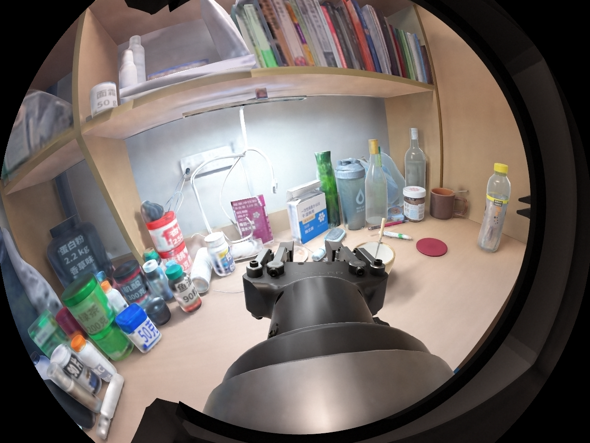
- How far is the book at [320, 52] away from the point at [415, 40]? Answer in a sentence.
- It's about 398mm.
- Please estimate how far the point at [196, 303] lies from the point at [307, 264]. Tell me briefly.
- Best guess: 378mm.
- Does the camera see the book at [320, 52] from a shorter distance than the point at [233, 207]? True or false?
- true
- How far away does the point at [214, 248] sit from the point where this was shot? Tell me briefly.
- 486mm, roughly.
